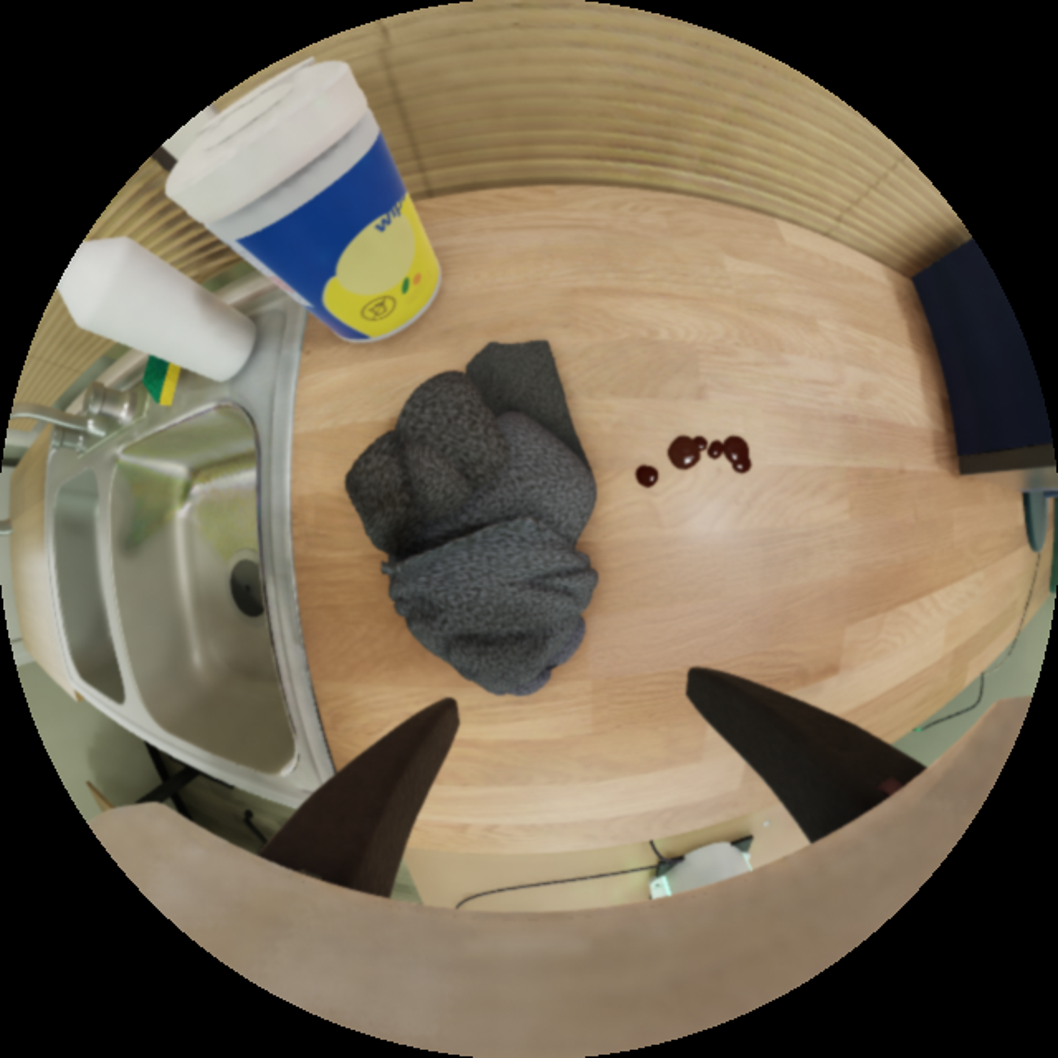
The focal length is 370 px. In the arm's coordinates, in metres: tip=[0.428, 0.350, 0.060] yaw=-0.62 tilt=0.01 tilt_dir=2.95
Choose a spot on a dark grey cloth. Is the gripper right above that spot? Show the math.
Dark grey cloth: pixel (465, 567)
Spot straight below the gripper: (560, 628)
Gap right in the picture ≈ -0.052 m
Gap up in the picture ≈ 0.043 m
Picture right, in the arm's axes = (cos(yaw), sin(yaw)) = (cos(-0.62), sin(-0.62)) = (0.814, -0.581)
Picture up, in the arm's axes = (-sin(yaw), cos(yaw)) = (0.581, 0.814)
Move = gap right * picture right + gap up * picture up = -0.052 * (0.814, -0.581) + 0.043 * (0.581, 0.814) = (-0.017, 0.065) m
Target = tip + move = (0.428, 0.350) + (-0.017, 0.065) = (0.411, 0.415) m
Length of the move = sqrt((-0.017)^2 + 0.065^2) = 0.067 m
Lined up (within 0.02 m)? 0.067 >= 0.02, so no
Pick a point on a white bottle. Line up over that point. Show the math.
White bottle: pixel (181, 311)
Spot straight below the gripper: (560, 628)
Gap right in the picture ≈ -0.271 m
Gap up in the picture ≈ 0.244 m
Picture right, in the arm's axes = (cos(yaw), sin(yaw)) = (cos(-0.62), sin(-0.62)) = (0.814, -0.581)
Picture up, in the arm's axes = (-sin(yaw), cos(yaw)) = (0.581, 0.814)
Move = gap right * picture right + gap up * picture up = -0.271 * (0.814, -0.581) + 0.244 * (0.581, 0.814) = (-0.079, 0.356) m
Target = tip + move = (0.428, 0.350) + (-0.079, 0.356) = (0.349, 0.706) m
Length of the move = sqrt((-0.079)^2 + 0.356^2) = 0.365 m
Lined up already (within 0.02 m)? 0.365 >= 0.02, so no
